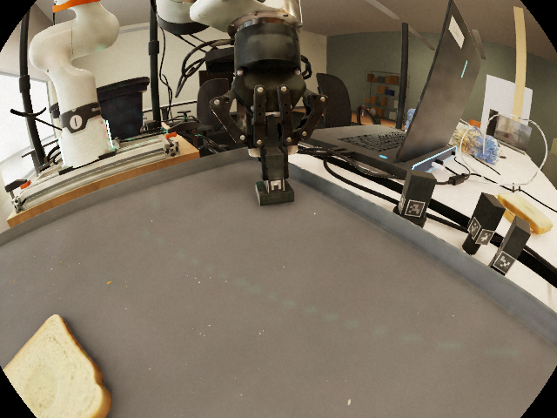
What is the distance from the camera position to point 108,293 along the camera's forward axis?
0.14 meters

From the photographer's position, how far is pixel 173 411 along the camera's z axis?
0.07 meters

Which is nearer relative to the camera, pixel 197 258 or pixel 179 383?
pixel 179 383

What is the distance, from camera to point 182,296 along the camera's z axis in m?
0.15

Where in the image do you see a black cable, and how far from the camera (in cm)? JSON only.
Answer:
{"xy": [361, 187], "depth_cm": 27.9}

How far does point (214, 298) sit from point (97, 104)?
56.5cm

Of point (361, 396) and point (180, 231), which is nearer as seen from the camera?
point (361, 396)

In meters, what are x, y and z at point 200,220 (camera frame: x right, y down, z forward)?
(-0.088, 0.013, 0.237)

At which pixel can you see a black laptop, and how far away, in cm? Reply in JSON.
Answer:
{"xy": [399, 151], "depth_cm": 28.8}

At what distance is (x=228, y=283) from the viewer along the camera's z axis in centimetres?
16.3

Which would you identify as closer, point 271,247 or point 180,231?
point 271,247

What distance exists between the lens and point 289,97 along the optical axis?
0.704ft

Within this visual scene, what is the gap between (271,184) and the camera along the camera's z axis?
0.25m

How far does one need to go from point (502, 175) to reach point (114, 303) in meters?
0.83

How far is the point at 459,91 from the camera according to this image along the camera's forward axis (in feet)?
1.01

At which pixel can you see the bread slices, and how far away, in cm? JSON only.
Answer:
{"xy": [525, 205], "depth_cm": 20.2}

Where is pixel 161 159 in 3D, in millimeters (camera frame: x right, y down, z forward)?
(-297, -125, 496)

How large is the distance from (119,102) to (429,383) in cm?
89.1

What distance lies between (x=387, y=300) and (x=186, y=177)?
0.34m

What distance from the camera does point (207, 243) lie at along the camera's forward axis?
8.04 inches
